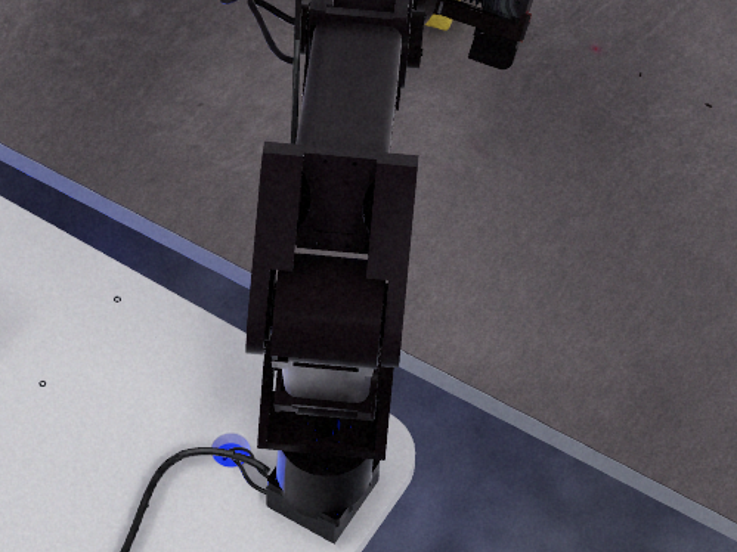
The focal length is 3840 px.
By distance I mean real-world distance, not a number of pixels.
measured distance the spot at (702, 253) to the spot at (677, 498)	18 cm
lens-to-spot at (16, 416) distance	250 cm
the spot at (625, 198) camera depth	258 cm
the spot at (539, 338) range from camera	252 cm
